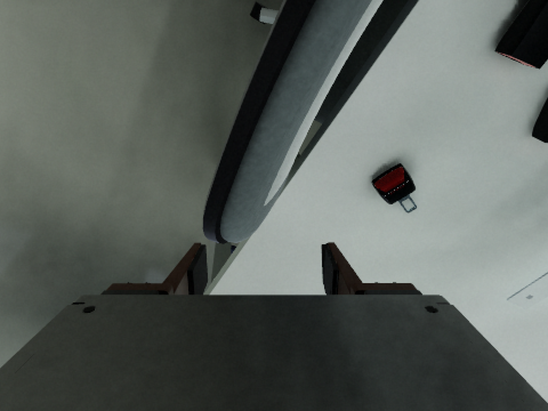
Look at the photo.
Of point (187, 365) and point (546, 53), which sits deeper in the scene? It would be point (546, 53).
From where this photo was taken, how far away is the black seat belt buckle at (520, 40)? 36 cm from the camera.
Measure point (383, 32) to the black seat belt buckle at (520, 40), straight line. Around 32 cm, point to point.
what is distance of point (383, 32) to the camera Depth: 63 cm.
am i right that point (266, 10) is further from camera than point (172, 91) no
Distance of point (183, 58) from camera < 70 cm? no
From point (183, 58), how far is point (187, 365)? It comes to 114 cm.
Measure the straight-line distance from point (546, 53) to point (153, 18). ~100 cm
